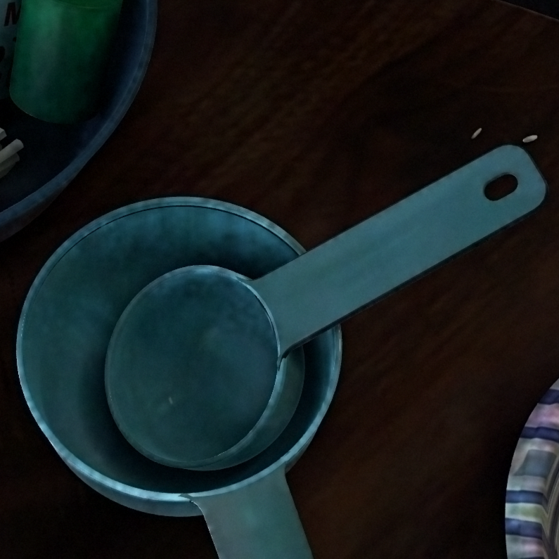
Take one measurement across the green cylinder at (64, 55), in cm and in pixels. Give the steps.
True size: about 3.0 cm
Edges: (14, 49), (110, 62)
Size in pixels = sqrt((110 - 14)^2 + (62 - 49)^2) = 97 px
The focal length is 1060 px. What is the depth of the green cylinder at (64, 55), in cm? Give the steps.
Depth = focal length * true size / size in pixels = 1060 * 3.0 / 97 = 32.8 cm
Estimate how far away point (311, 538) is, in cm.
33.1
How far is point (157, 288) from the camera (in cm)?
32.4
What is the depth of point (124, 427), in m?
0.315
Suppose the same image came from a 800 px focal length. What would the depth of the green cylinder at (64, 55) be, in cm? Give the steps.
Depth = focal length * true size / size in pixels = 800 * 3.0 / 97 = 24.7 cm
